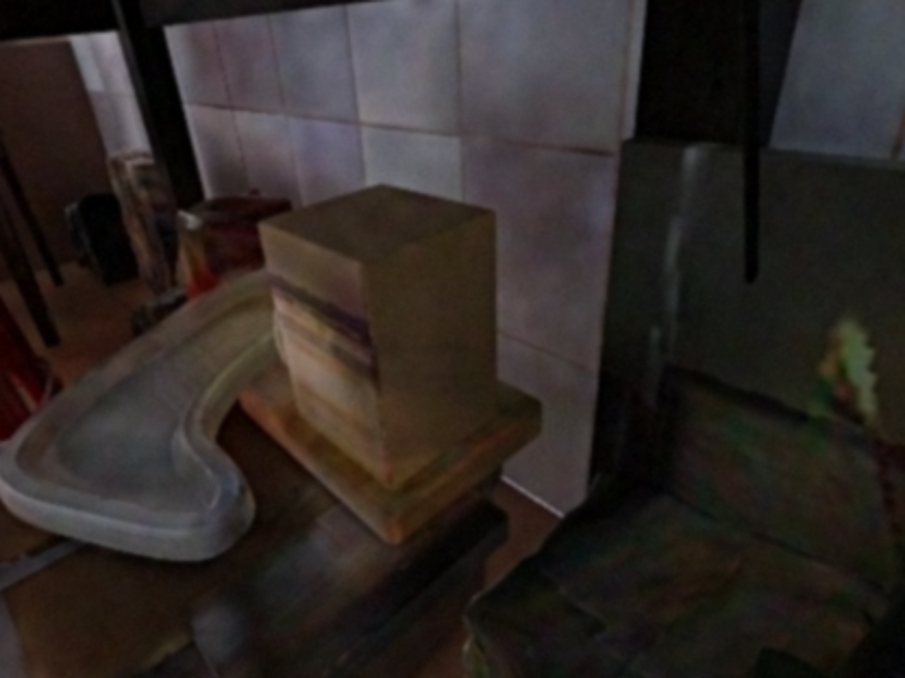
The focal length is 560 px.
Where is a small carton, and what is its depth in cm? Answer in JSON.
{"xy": [381, 283], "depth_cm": 35.6}
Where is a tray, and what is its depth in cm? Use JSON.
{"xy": [83, 450], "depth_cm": 53.4}
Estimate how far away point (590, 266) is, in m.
0.61
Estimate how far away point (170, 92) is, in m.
1.15
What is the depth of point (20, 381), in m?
1.06
